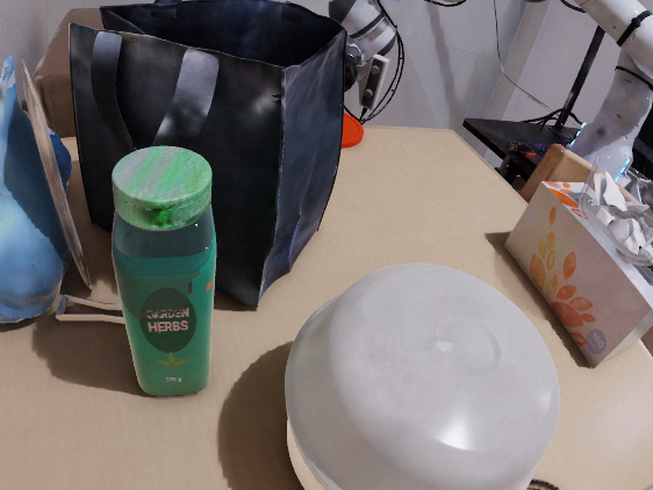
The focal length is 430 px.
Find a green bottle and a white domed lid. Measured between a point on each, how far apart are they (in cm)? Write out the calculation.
Green bottle: pixel (177, 362), depth ≈ 30.6 cm
White domed lid: pixel (450, 449), depth ≈ 19.7 cm
Offset across the image ≈ 16.7 cm
Depth offset = 30.6 − 19.7 = 10.9 cm
Total distance = √(offset across the image² + depth offset²) = √(16.7² + 10.9²) = 19.9 cm
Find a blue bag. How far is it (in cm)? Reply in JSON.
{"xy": [23, 254], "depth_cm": 31.1}
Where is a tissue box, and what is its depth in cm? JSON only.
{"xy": [589, 298], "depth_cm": 43.7}
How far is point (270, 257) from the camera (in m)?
0.406
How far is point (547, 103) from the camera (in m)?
1.899
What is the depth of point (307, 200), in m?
0.439
